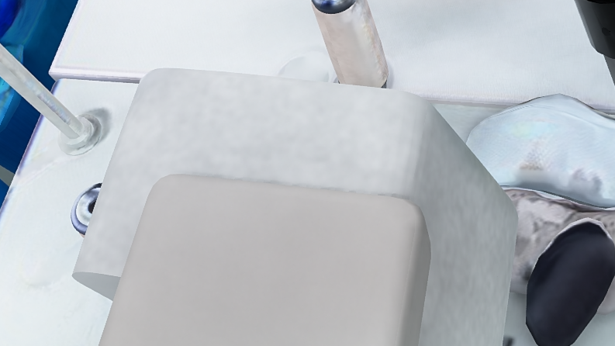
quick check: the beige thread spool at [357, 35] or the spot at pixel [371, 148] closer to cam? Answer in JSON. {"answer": "spot at pixel [371, 148]"}
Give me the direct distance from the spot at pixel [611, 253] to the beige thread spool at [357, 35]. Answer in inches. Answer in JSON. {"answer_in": 8.3}
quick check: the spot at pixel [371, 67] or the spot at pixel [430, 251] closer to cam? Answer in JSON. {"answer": "spot at pixel [430, 251]"}
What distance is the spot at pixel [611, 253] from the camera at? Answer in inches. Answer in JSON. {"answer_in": 16.7}
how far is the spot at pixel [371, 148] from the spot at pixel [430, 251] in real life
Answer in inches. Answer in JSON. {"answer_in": 1.9}
